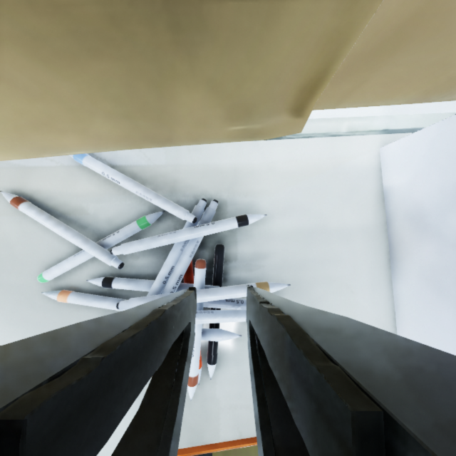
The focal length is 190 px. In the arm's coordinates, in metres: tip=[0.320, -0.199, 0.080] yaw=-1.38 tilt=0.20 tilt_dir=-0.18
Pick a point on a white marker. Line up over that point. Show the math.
White marker: pixel (125, 232)
Going straight down, the gripper lands at: (217, 255)
Gap right in the image ~ -0.082 m
Gap up in the image ~ 0.022 m
Image right, in the arm's axes = (cos(yaw), sin(yaw)) = (cos(-1.38), sin(-1.38)) = (0.190, -0.982)
Image up, in the arm's axes = (-sin(yaw), cos(yaw)) = (0.982, 0.190)
Move = gap right * image right + gap up * image up = -0.082 * (0.190, -0.982) + 0.022 * (0.982, 0.190) = (0.006, 0.085) m
Goal = tip + move = (0.320, -0.199) + (0.006, 0.085) = (0.326, -0.114) m
Length of the move = sqrt(0.006**2 + 0.085**2) = 0.085 m
Lined up before moving (within 0.02 m)? 0.085 >= 0.02, so no
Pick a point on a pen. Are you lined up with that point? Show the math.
Pen: pixel (167, 268)
Going straight down, the gripper lands at: (217, 255)
Gap right in the image ~ -0.042 m
Gap up in the image ~ -0.008 m
Image right, in the arm's axes = (cos(yaw), sin(yaw)) = (cos(-1.38), sin(-1.38)) = (0.190, -0.982)
Image up, in the arm's axes = (-sin(yaw), cos(yaw)) = (0.982, 0.190)
Move = gap right * image right + gap up * image up = -0.042 * (0.190, -0.982) + (-0.008) * (0.982, 0.190) = (-0.016, 0.040) m
Goal = tip + move = (0.320, -0.199) + (-0.016, 0.040) = (0.304, -0.159) m
Length of the move = sqrt((-0.016)**2 + 0.040**2) = 0.043 m
Lined up (within 0.02 m)? 0.043 >= 0.02, so no
